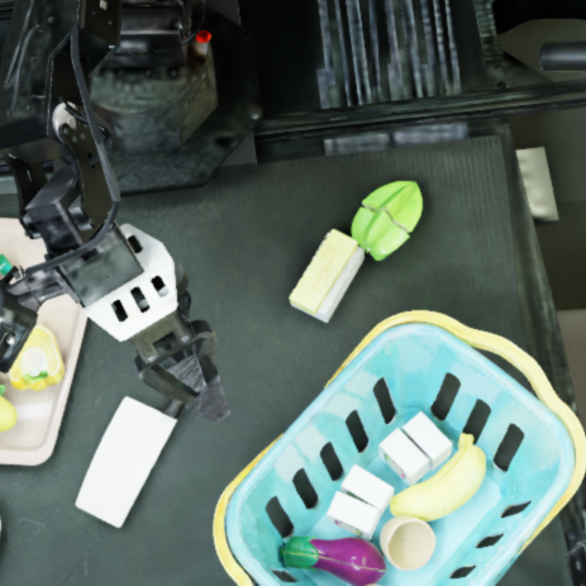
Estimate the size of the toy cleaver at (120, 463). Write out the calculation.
Physical size ≈ 10.5 cm
Edges: (93, 516), (151, 407)
Size in the image = sqrt((151 - 93)^2 + (516 - 407)^2) = 123 px
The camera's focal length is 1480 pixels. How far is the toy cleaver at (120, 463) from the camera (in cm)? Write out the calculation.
Distance = focal length * physical size / size in the image = 1480 * 10.5 / 123 = 126.3 cm
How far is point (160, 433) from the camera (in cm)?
126.8
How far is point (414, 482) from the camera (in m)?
1.216
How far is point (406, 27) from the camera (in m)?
1.400
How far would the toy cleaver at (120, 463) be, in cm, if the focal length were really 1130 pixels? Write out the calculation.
Distance = focal length * physical size / size in the image = 1130 * 10.5 / 123 = 96.5 cm
